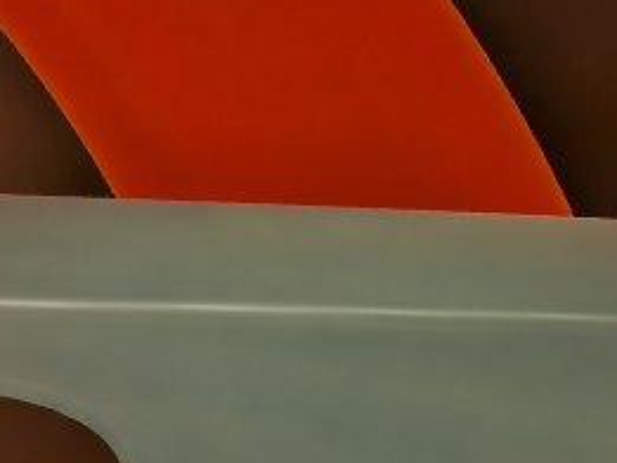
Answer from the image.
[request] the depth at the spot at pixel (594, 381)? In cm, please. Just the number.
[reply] 4.8
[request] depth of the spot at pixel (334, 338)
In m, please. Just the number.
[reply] 0.048
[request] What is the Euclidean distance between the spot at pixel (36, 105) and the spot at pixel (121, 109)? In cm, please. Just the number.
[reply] 1.7
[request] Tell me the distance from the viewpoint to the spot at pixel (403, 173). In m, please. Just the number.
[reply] 0.062
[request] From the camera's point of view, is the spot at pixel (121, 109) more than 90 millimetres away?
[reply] Nope
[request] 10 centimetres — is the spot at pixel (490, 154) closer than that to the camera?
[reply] Yep
